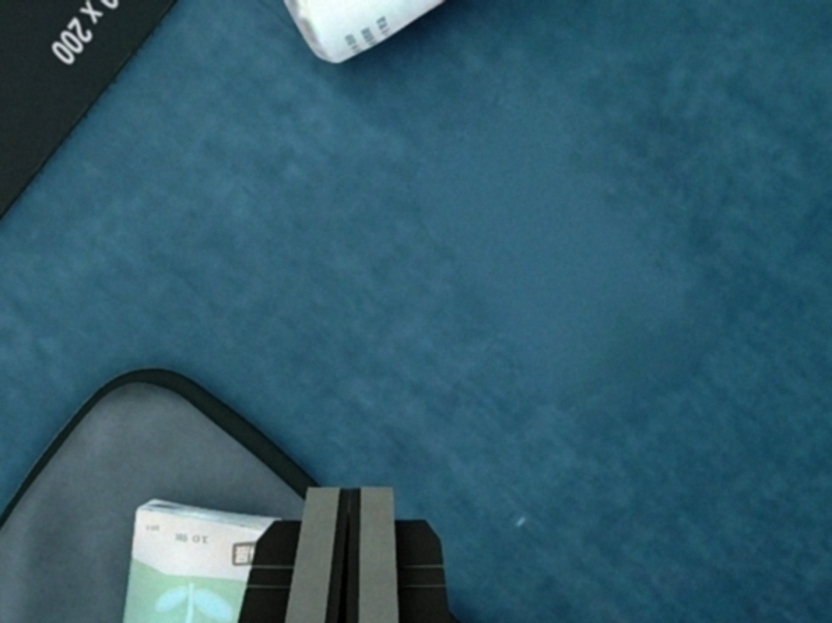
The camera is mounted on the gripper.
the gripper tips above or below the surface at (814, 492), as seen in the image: below
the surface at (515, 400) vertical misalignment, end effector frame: down by 6.8 cm
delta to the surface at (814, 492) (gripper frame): right by 15.2 cm; down by 8.5 cm; forward by 13.6 cm
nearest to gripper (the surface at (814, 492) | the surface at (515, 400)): surface at (515, 400)
